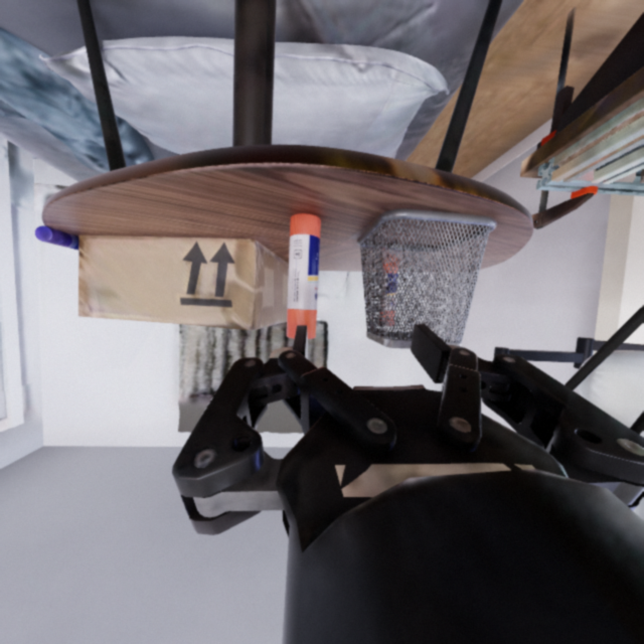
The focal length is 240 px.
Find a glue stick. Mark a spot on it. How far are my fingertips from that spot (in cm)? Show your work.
Where the fingertips would meet: pixel (359, 332), depth ≈ 17.2 cm
Glue stick: pixel (299, 251), depth ≈ 19.7 cm
Forward = object depth − fingertip depth = 19.7 − 17.2 = 2.5 cm
Right of the fingertips ≈ -4.5 cm
Down from the fingertips ≈ -6.6 cm
Total distance = √(forward² + right² + down²) = √(2.5² + (-4.5)² + (-6.6)²) = 8.4 cm
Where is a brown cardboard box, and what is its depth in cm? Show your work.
Position in the image: (253, 298)
Edges: (181, 324), (184, 237)
Size in the image = √((184 − 181)² + (324 − 237)²) = 87 px
Real size ≈ 10.5 cm
Distance = focal length × real size ÷ size in the image = 240 × 10.5 ÷ 87 = 29.0 cm
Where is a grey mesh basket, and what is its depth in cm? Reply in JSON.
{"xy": [409, 214], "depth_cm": 17.6}
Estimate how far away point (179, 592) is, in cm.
107.0
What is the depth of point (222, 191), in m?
0.163
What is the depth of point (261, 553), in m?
1.249
